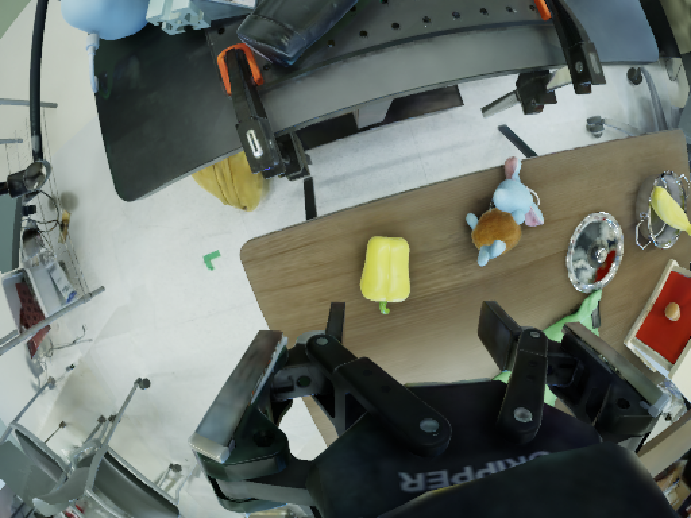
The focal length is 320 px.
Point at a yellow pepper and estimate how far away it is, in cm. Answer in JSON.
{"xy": [388, 275], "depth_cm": 27.0}
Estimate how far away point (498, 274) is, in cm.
30.7
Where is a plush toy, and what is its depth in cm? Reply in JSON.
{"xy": [514, 200], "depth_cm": 24.8}
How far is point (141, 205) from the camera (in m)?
1.01
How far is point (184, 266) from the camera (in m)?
1.07
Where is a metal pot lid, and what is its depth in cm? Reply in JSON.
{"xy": [587, 263], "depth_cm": 29.5}
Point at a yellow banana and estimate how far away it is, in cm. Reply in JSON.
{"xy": [660, 200], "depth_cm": 23.6}
